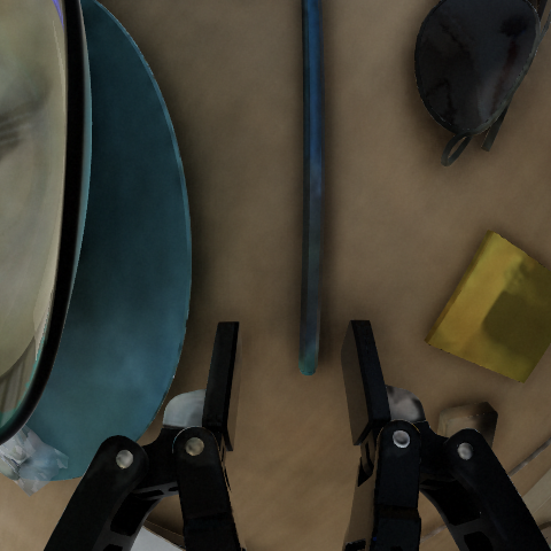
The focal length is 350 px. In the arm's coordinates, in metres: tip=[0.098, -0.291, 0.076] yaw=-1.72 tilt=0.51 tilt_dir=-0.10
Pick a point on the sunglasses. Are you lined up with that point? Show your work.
Sunglasses: at (487, 43)
Spot straight below the gripper: (289, 319)
Error right in the image ≈ 0.070 m
Error up in the image ≈ 0.108 m
Image right, in the arm's axes = (cos(yaw), sin(yaw)) = (cos(-1.72), sin(-1.72)) = (-0.149, -0.989)
Image up, in the arm's axes = (-sin(yaw), cos(yaw)) = (0.989, -0.149)
Move = error right × image right + error up × image up = 0.070 × (-0.149, -0.989) + 0.108 × (0.989, -0.149) = (0.096, -0.085) m
Goal = tip + move = (0.098, -0.291) + (0.096, -0.085) = (0.194, -0.376) m
Length of the move = √(0.096² + (-0.085)²) = 0.128 m
Lined up (within 0.02 m)? 0.128 ≥ 0.02, so no
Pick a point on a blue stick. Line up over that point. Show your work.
Blue stick: at (316, 106)
Spot straight below the gripper: (289, 319)
Error right in the image ≈ 0.008 m
Error up in the image ≈ 0.079 m
Image right, in the arm's axes = (cos(yaw), sin(yaw)) = (cos(-1.72), sin(-1.72)) = (-0.149, -0.989)
Image up, in the arm's axes = (-sin(yaw), cos(yaw)) = (0.989, -0.149)
Move = error right × image right + error up × image up = 0.008 × (-0.149, -0.989) + 0.079 × (0.989, -0.149) = (0.077, -0.020) m
Goal = tip + move = (0.098, -0.291) + (0.077, -0.020) = (0.175, -0.311) m
Length of the move = √(0.077² + (-0.020)²) = 0.080 m
Lined up before the move (within 0.02 m)? 0.080 ≥ 0.02, so no
